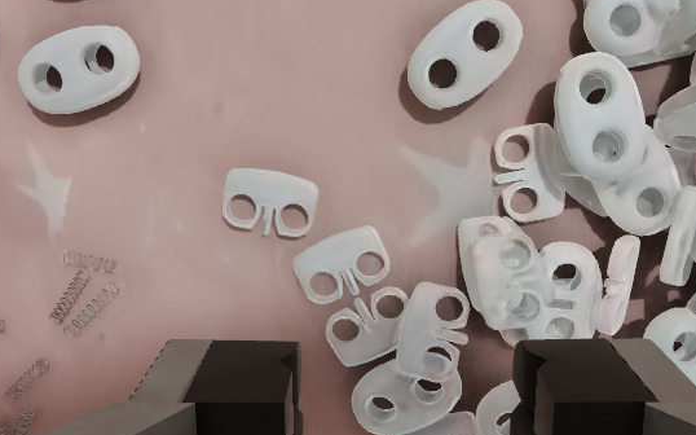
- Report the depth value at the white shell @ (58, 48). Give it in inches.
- Roughly 4.9 in.
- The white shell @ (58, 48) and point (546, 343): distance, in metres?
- ~0.097 m
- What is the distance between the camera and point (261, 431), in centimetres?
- It's about 6.6 cm away.
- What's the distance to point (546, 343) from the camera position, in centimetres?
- I'd estimate 7.8 cm.
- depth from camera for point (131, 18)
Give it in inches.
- The depth is 5.2 in.
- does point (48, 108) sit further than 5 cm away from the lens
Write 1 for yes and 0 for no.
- 1
